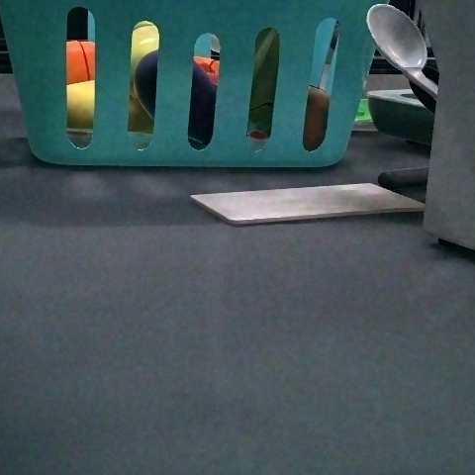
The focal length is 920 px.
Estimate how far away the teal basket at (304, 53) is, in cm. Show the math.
Physical span ≈ 18.9 cm
Opposite edges: (15, 83), (365, 83)
Span in pixels = 365 − 15 = 350 px
Depth = focal length × physical span ÷ span in pixels = 920 × 18.9 ÷ 350 = 49.7 cm
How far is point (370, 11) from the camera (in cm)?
39.9
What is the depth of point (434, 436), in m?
0.225
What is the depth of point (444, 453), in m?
0.217
